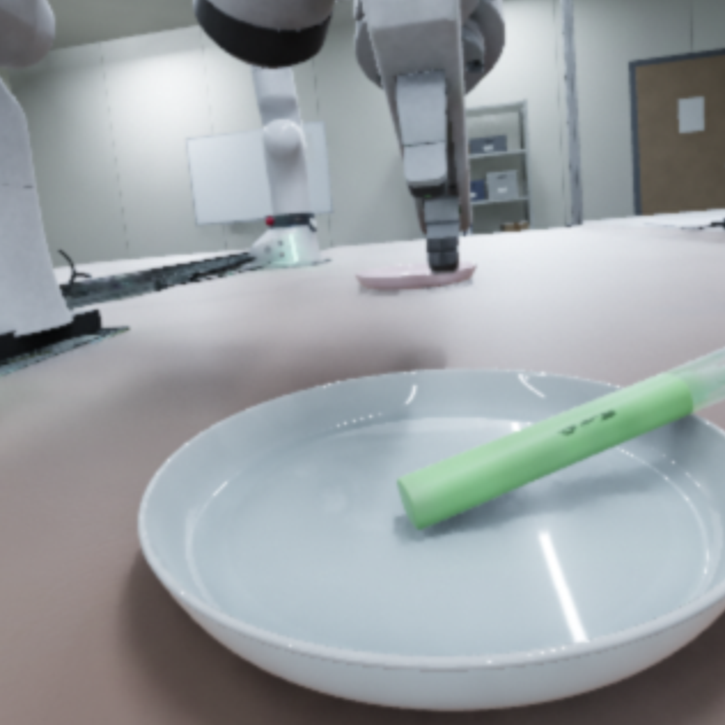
Input: Can you tell if the green marker @ (604, 418) is more than 25 cm away from the camera? Reply YES or NO.
Output: NO
Input: How far does the surface at (694, 478) lie from the point of view of this shot? Round it.
Output: 18 cm
Input: depth of the plate @ (384, 281)
Round it.
Output: 76 cm
Input: The surface at (556, 517) — depth? Round it.
Output: 18 cm
Input: Please compute the straight-line distance between the surface at (232, 443) and the surface at (122, 632). Round it.
Output: 9 cm
Input: What's the as-the-crow-flies distance from the plate @ (384, 281) to the green marker @ (604, 418)? Round it.
Output: 60 cm
